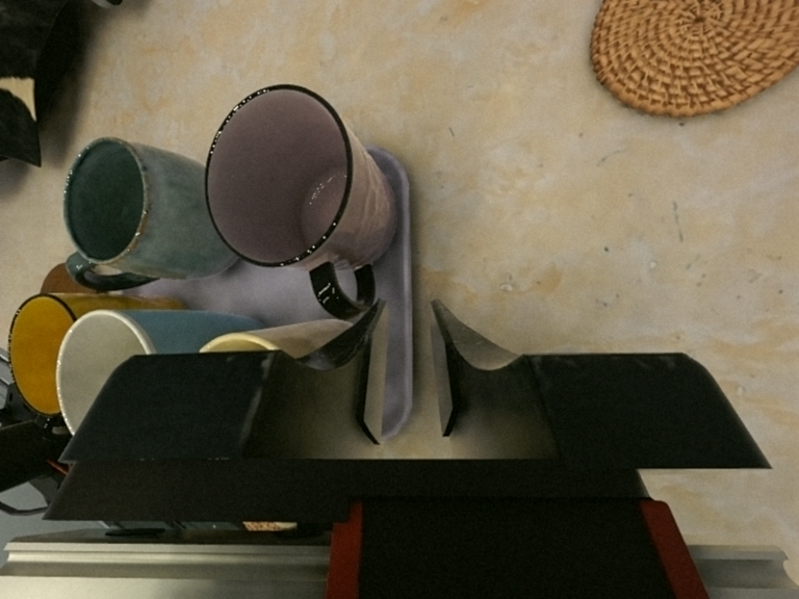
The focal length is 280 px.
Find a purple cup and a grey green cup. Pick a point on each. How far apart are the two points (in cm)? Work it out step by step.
Purple cup: at (285, 188), depth ≈ 20.1 cm
Grey green cup: at (107, 193), depth ≈ 20.9 cm
Gap in the image plane ≈ 13.8 cm
Depth gap = 20.9 - 20.1 = 0.8 cm
Straight-line distance = sqrt(gap in the image plane^2 + depth gap^2) = sqrt(13.8^2 + 0.8^2) = 13.8 cm
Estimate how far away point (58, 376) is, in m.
0.16
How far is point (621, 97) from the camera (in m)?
0.17
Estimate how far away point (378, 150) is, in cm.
20.1
